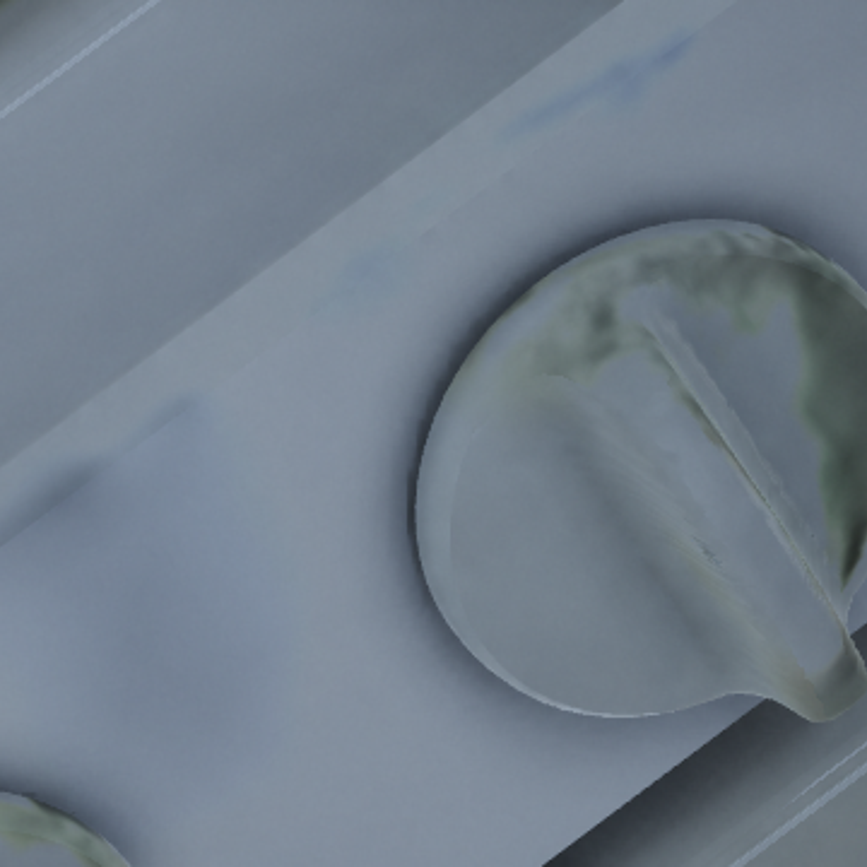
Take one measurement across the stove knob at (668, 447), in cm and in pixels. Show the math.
Physical size ≈ 5.3 cm
Edges: (616, 717), (713, 219)
Size in the image = sqrt((713 - 616)^2 + (717 - 219)^2) = 507 px
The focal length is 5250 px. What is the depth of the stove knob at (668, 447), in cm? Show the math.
Distance from the camera = focal length * physical size / size in the image = 5250 * 5.3 / 507 = 54.9 cm
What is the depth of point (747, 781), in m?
0.554
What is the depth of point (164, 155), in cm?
49.4
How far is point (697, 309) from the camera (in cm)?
50.6
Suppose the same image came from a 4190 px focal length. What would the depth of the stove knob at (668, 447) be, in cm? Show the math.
Distance from the camera = focal length * physical size / size in the image = 4190 * 5.3 / 507 = 43.8 cm
